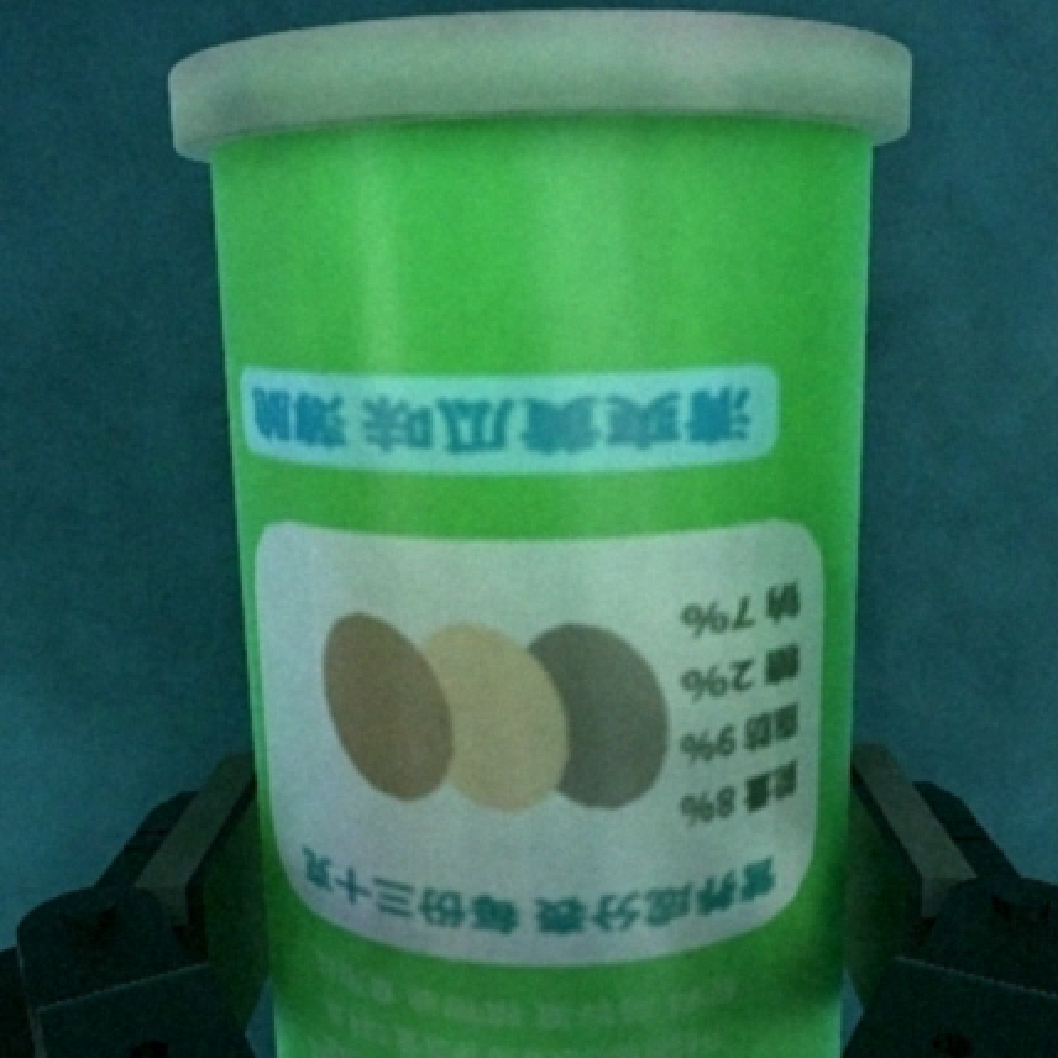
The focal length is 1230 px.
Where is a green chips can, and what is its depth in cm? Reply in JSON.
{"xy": [562, 596], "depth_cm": 10.1}
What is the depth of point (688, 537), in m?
0.102
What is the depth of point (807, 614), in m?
0.111
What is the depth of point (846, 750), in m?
0.124
